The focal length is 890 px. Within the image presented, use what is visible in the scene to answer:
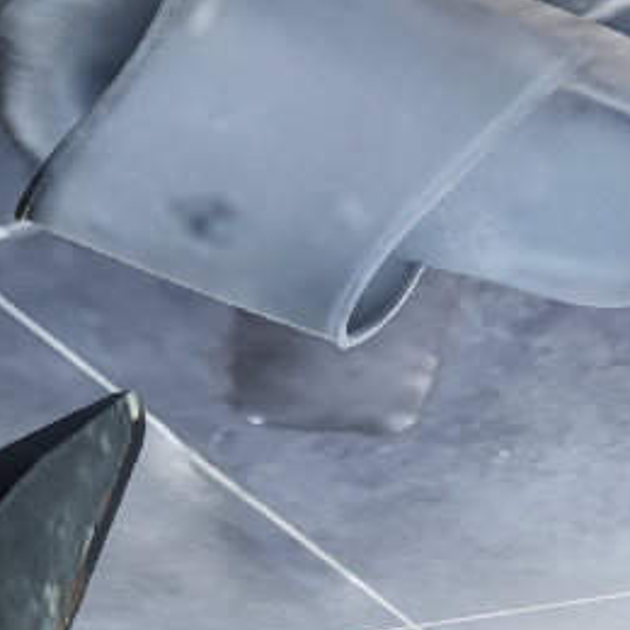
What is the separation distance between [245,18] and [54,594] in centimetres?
15.4

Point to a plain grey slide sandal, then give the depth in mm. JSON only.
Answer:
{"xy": [420, 124], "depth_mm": 220}

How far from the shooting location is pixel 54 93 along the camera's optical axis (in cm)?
26.8

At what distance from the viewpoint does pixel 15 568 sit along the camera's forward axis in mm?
93

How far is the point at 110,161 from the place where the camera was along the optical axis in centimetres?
22.2

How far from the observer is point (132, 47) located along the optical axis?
25.1 cm

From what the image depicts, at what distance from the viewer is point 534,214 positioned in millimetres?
281

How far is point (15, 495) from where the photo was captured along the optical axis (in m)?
0.094

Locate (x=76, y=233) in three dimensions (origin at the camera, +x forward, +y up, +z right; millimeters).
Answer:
(237, 22, -59)

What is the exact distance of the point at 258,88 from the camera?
0.713 feet

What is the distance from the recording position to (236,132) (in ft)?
0.717

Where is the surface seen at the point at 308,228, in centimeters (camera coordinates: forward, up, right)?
(22.3, 2.2, 0.0)

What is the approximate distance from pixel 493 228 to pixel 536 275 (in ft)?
0.074
